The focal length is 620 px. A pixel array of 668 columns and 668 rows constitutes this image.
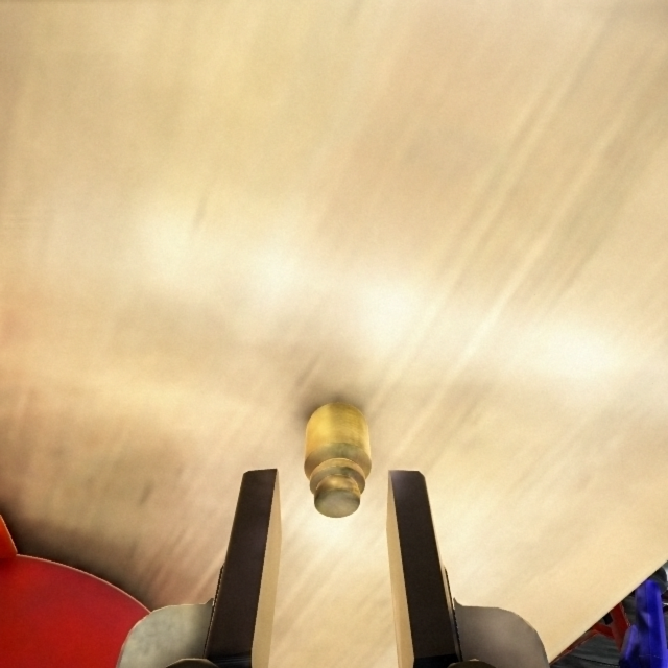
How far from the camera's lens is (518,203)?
0.114m

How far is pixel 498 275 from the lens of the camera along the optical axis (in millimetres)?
122

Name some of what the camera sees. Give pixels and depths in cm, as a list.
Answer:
- gold stepped cylinder (339, 468): 12.1 cm

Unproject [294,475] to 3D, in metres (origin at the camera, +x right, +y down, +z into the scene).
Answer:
(-0.009, 0.034, 0.150)

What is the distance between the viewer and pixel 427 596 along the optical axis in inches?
3.59

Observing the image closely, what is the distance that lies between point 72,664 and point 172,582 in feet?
0.119

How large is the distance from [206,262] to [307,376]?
33mm

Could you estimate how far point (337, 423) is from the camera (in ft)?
0.428

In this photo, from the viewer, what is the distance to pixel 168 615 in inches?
3.60

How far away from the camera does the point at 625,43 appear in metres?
0.100

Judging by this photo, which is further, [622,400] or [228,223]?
[622,400]

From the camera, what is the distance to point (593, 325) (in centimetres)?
12.8

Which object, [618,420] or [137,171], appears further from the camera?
[618,420]

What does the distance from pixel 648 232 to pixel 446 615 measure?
79mm

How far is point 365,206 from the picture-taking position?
11.4 centimetres

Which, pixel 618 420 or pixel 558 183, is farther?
pixel 618 420

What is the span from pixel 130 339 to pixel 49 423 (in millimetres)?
31

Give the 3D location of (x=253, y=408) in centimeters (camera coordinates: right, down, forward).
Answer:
(-1.8, 1.7, 13.8)
